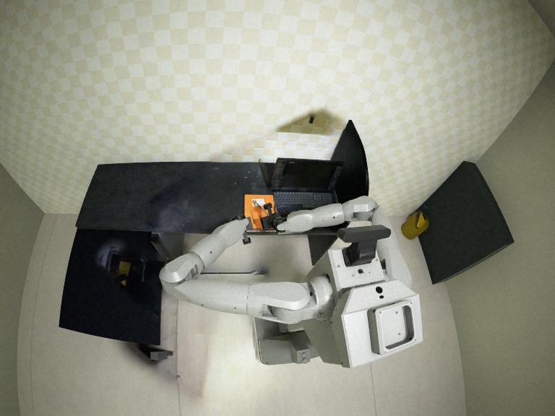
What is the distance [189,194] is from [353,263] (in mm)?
1288

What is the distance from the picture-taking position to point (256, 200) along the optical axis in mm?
1624

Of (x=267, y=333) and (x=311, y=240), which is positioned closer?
(x=267, y=333)

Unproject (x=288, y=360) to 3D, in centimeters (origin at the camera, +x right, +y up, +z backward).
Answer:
(7.9, -107.6, -147.2)

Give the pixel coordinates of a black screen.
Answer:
(300, 180)

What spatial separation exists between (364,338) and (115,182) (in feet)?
6.233

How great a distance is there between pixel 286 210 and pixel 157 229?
0.887 m

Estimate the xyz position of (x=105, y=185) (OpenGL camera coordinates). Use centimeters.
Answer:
(-134.5, 17.3, -155.3)

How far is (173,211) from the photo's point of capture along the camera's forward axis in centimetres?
154.3

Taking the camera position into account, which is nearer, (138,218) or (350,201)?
(350,201)

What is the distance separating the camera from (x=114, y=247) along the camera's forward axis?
5.526 ft

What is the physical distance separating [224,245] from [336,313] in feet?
1.803

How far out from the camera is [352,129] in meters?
1.542

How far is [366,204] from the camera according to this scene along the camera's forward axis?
1.091 metres

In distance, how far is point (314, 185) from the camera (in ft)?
5.748

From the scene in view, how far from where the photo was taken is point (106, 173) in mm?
1613

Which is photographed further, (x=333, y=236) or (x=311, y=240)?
(x=311, y=240)

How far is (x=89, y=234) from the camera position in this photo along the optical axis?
168.9 cm
